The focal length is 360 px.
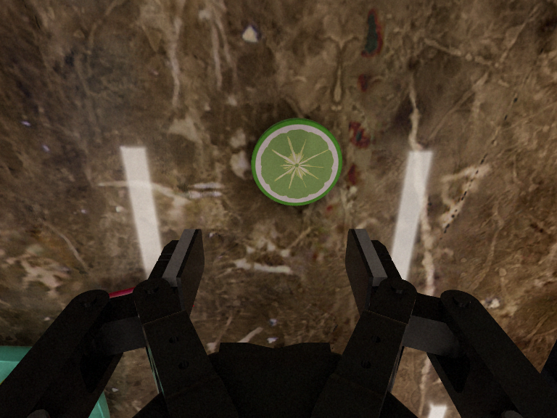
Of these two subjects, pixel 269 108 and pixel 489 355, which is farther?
pixel 269 108

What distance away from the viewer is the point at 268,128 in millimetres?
194

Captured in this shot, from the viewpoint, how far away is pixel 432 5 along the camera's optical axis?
0.561 ft

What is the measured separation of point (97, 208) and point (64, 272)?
0.06m

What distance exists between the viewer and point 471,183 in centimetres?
21.5

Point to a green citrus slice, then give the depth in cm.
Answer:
(289, 166), 19.8 cm

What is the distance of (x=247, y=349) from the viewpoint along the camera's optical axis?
0.10 metres

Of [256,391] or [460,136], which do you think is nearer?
[256,391]

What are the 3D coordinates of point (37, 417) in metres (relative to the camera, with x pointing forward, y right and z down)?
(0.080, -0.054, 0.047)

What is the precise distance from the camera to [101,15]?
16.8 cm

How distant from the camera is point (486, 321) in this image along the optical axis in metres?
0.11

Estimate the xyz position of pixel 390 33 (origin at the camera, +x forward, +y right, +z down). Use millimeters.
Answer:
(176, 55, -86)

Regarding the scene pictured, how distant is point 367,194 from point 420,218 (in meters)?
0.04

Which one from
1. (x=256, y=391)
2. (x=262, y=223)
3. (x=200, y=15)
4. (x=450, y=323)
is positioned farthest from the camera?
(x=262, y=223)

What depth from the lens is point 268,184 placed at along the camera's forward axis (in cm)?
20.2

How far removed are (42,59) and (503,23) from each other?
22.6 centimetres

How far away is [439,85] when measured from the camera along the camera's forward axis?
0.618ft

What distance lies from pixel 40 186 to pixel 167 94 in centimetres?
9.5
